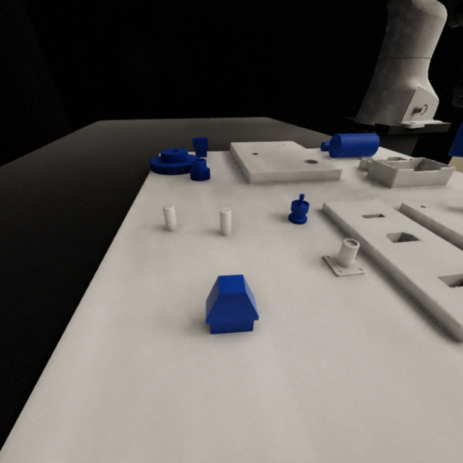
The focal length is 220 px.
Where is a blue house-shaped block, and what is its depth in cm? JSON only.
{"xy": [226, 304], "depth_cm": 7.9}
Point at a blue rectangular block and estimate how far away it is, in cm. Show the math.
Pixel: (203, 146)
Opposite edges: (200, 137), (201, 157)
Apparent size = √((201 − 200)² + (157 − 137)²) = 20 px
Actual size ≈ 2.7 cm
Depth = focal length × actual size / apparent size = 220 × 2.7 / 20 = 29.7 cm
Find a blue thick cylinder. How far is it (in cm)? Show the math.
Pixel: (337, 148)
Opposite edges: (353, 133), (354, 157)
Apparent size = √((354 − 353)² + (157 − 133)²) = 24 px
Actual size ≈ 3.3 cm
Depth = focal length × actual size / apparent size = 220 × 3.3 / 24 = 30.2 cm
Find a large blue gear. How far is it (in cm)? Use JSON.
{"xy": [172, 160], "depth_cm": 26.0}
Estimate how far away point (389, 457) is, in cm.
6.1
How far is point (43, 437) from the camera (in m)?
0.064
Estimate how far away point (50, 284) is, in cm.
12.2
